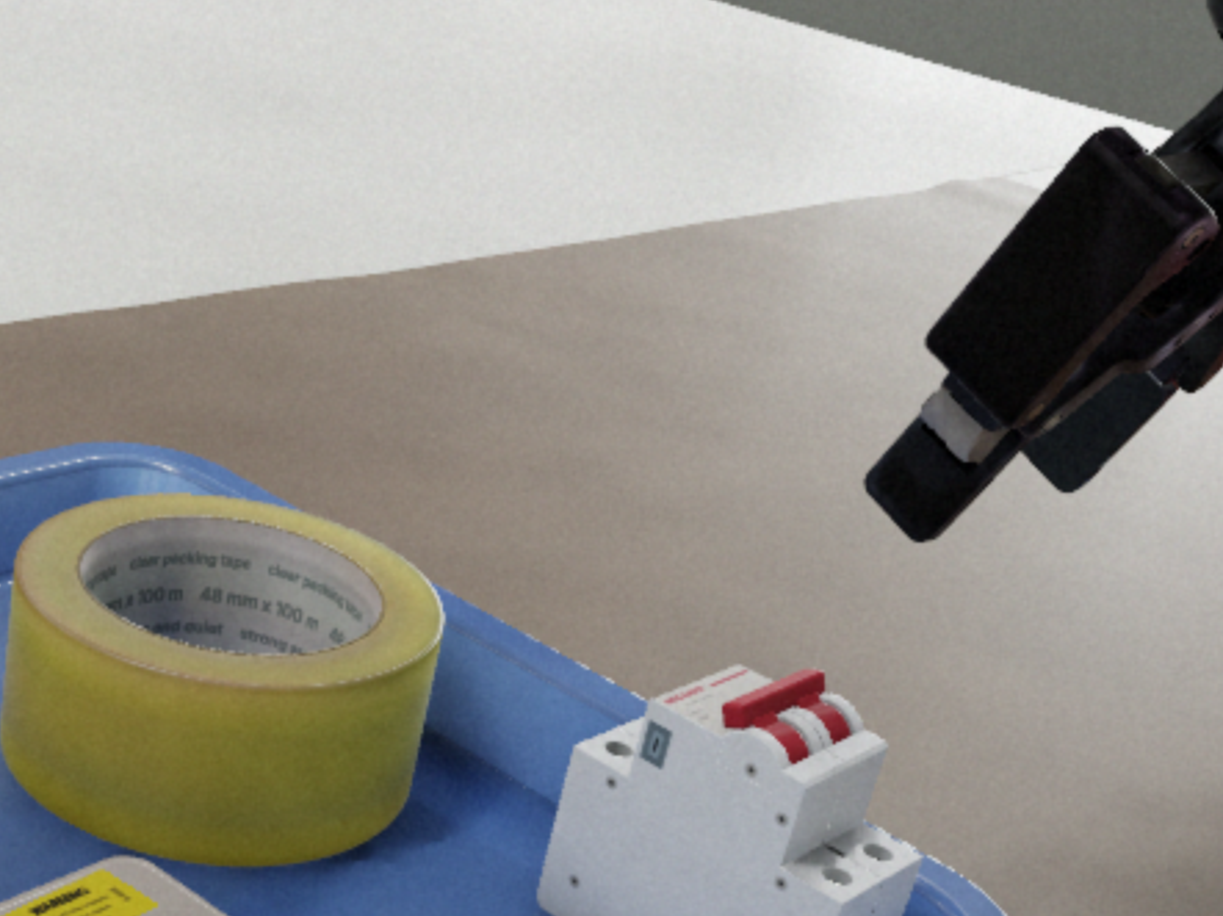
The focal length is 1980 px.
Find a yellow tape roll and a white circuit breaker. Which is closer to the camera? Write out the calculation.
Yellow tape roll: at (125, 607), depth ≈ 54.3 cm
White circuit breaker: at (718, 795), depth ≈ 44.7 cm
Depths: 44.7 < 54.3
Closer to the camera: white circuit breaker
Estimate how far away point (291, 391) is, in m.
0.81
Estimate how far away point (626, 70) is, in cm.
165.4
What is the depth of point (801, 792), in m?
0.43
